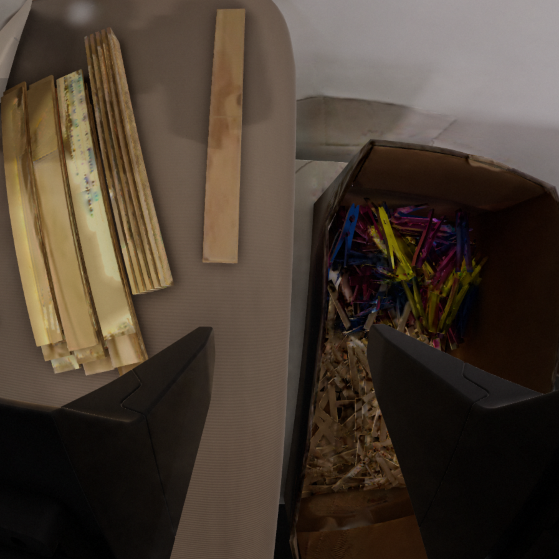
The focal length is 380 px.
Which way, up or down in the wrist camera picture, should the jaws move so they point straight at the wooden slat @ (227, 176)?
up
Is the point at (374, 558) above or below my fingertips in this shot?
below
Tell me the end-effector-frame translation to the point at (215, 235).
34 mm to the left, 6 mm up, 105 mm forward
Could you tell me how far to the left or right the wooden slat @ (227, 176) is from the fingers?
28 mm to the left
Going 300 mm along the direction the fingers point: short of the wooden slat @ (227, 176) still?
nope
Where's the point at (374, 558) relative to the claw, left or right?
right
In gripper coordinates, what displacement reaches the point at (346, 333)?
118 mm to the right, 203 mm down, 381 mm forward
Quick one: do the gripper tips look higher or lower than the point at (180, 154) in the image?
lower
